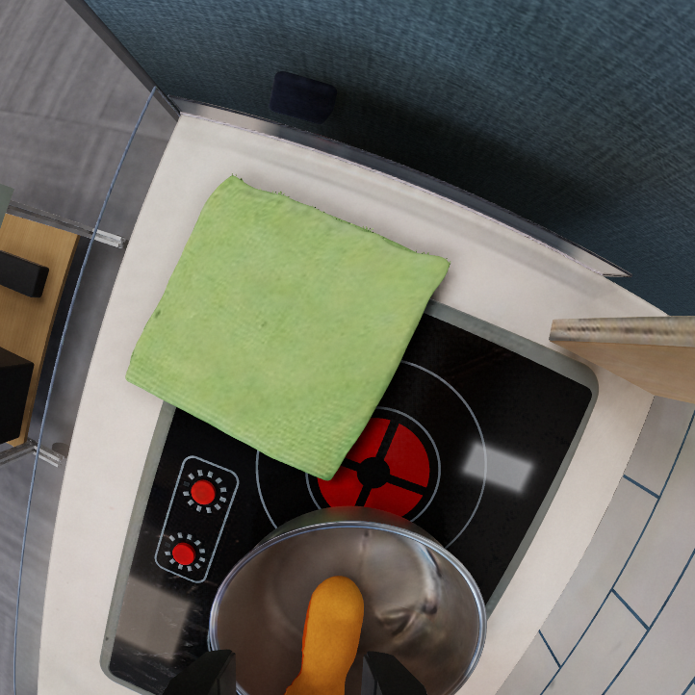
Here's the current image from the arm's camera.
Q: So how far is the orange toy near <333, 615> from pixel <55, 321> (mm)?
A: 906 mm
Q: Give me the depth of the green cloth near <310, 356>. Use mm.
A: 203 mm
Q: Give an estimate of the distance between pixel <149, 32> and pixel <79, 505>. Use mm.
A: 317 mm
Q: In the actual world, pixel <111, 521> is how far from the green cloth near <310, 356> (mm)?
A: 141 mm
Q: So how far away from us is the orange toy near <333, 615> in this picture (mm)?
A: 192 mm
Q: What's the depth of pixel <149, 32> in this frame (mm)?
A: 272 mm
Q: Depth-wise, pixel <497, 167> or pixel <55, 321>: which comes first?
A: Pixel <497, 167>
